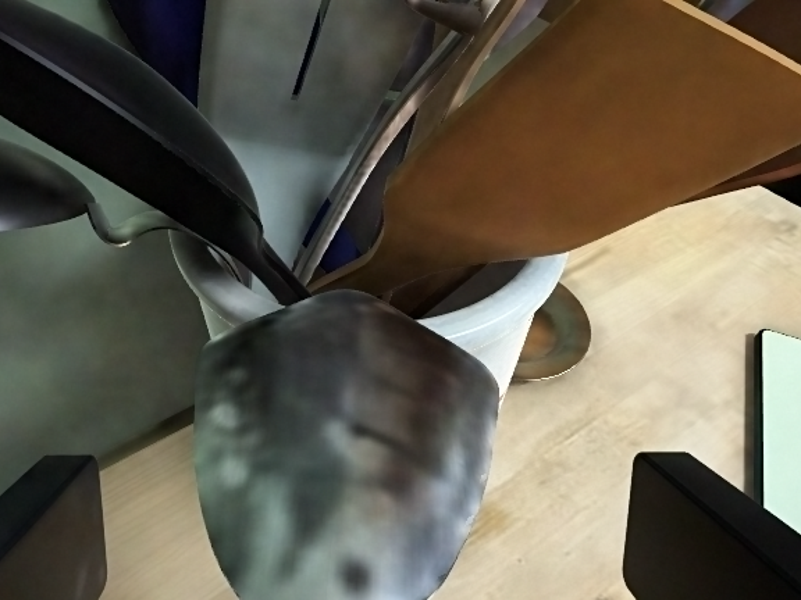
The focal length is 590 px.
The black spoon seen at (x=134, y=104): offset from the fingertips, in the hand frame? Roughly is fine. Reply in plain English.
To get to the black spoon seen at (x=134, y=104): 4 centimetres left, 6 centimetres up and 2 centimetres forward.
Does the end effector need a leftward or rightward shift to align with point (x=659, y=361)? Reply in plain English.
That's right.
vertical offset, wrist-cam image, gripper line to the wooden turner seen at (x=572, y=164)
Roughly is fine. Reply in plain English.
You need 5 centimetres up.
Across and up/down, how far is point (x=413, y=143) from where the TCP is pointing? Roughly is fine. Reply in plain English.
Correction is 2 centimetres right and 6 centimetres up.
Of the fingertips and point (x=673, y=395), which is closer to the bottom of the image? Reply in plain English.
The fingertips are closer to the bottom edge than point (x=673, y=395).
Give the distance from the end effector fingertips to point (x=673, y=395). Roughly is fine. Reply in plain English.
My estimate: 34 centimetres.
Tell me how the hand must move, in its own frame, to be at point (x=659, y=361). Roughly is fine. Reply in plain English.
The hand-frame displacement from the fingertips to point (x=659, y=361) is 20 centimetres right, 6 centimetres down and 28 centimetres forward.
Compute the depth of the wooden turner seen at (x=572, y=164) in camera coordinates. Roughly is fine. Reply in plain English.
13 centimetres, roughly.
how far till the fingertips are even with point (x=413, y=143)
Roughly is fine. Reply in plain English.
Estimated 13 centimetres.
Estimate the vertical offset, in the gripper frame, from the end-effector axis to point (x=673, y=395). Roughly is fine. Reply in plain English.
The up/down move of the end effector in its own frame that lines it up with point (x=673, y=395) is 8 centimetres down.
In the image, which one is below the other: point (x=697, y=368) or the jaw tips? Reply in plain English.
In the image, the jaw tips are below point (x=697, y=368).
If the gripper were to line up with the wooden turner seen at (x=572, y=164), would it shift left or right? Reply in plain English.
Right!
